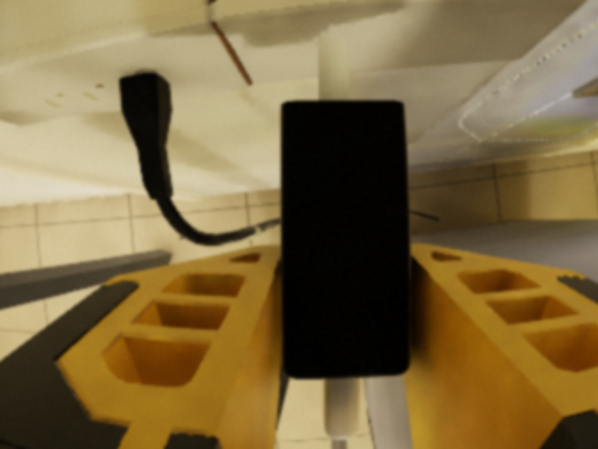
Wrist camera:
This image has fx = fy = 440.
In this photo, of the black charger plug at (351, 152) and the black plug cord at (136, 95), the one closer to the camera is the black charger plug.
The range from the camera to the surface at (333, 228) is 73 mm.
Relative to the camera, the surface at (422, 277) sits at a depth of 74 mm.
